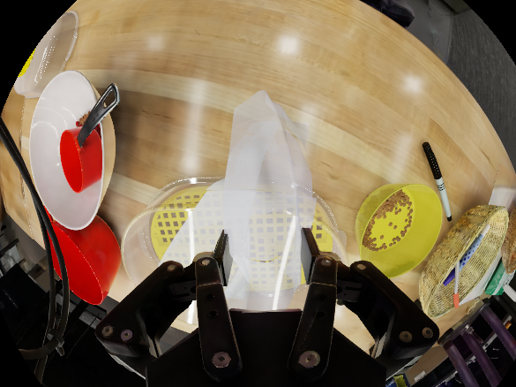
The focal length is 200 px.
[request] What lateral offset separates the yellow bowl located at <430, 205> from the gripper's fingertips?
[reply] Best guess: 20 centimeters right.
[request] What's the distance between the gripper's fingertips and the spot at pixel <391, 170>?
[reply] Approximately 17 centimeters.
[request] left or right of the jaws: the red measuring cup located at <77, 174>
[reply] Left for the red measuring cup located at <77, 174>.
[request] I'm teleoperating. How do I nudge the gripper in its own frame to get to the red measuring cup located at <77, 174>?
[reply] The gripper should go 24 centimeters left, 6 centimeters up and 4 centimeters forward.
